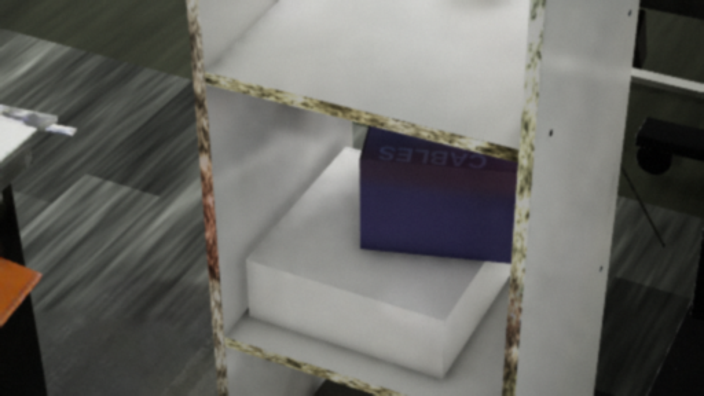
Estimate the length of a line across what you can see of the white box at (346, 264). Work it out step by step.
Physical size ≈ 22.3 cm
Opposite edges: (284, 217), (460, 350)
Size in the image = √((460 - 284)² + (350 - 217)²) = 221 px
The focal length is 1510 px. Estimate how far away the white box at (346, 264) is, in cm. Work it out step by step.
Depth = focal length × physical size / size in the image = 1510 × 22.3 / 221 = 152.4 cm
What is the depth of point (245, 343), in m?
1.456
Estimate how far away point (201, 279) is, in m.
2.807
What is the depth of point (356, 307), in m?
1.413
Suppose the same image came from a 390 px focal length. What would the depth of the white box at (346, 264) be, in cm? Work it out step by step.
Depth = focal length × physical size / size in the image = 390 × 22.3 / 221 = 39.4 cm
